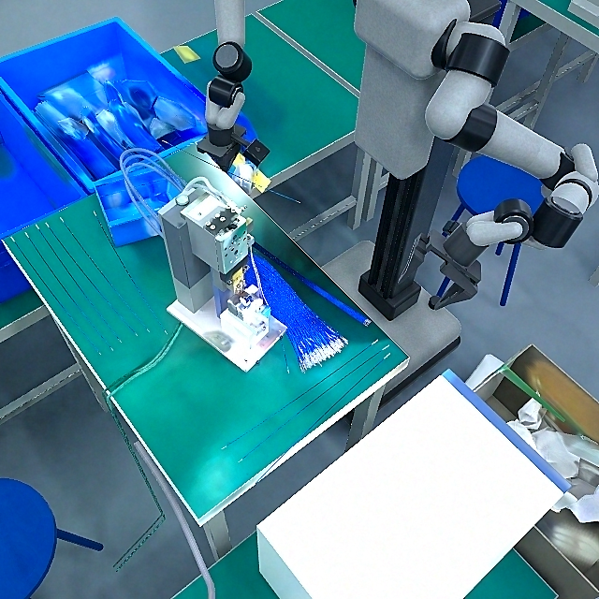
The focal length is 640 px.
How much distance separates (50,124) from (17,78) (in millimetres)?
183

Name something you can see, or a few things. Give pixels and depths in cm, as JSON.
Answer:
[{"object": "grey press machine", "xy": [199, 265], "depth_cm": 115.5}, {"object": "white cabinet", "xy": [382, 504], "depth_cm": 101.1}, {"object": "blue wires", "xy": [326, 351], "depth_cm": 124.1}]

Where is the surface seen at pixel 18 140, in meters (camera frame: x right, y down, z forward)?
(-0.769, -0.433, 1.762)

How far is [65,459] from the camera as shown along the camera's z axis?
77.40 inches

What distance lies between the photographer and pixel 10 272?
61.51 inches

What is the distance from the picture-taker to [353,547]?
974 mm

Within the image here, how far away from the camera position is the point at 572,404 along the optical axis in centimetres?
147.6

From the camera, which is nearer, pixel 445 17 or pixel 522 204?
pixel 522 204

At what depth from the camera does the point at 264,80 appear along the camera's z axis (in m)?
2.137

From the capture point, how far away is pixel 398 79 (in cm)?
124.5

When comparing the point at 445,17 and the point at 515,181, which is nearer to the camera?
the point at 445,17

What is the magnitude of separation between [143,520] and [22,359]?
2.298 ft

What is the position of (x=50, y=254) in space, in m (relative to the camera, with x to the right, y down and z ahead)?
(-0.529, -0.096, 1.368)

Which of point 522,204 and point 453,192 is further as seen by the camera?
point 453,192

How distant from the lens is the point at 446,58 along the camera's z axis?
1.130 m

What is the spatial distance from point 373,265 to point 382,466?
0.968 metres

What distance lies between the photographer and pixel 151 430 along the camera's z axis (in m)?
1.158

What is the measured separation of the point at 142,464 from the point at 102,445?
0.471 feet
